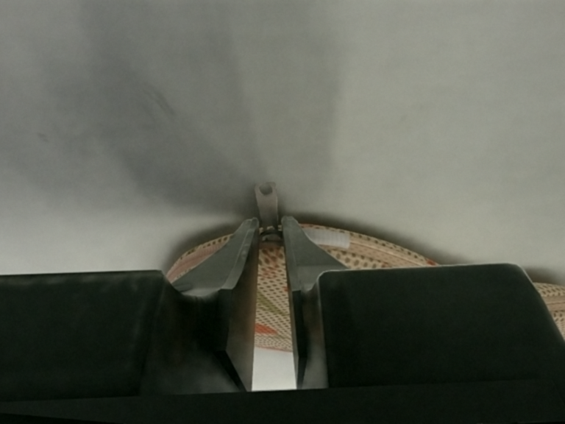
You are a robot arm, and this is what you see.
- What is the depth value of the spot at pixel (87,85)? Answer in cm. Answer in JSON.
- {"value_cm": 9.7}
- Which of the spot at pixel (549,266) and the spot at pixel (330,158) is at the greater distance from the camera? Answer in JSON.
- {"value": "spot at pixel (549,266)"}
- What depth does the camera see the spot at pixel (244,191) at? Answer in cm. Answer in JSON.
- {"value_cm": 14.1}
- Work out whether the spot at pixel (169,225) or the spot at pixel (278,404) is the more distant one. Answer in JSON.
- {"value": "spot at pixel (169,225)"}
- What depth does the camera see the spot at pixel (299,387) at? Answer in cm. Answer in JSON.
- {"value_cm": 10.1}
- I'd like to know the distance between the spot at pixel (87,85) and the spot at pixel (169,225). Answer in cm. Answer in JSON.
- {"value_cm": 7.9}
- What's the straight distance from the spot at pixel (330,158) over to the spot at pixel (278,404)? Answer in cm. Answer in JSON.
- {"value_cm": 10.7}
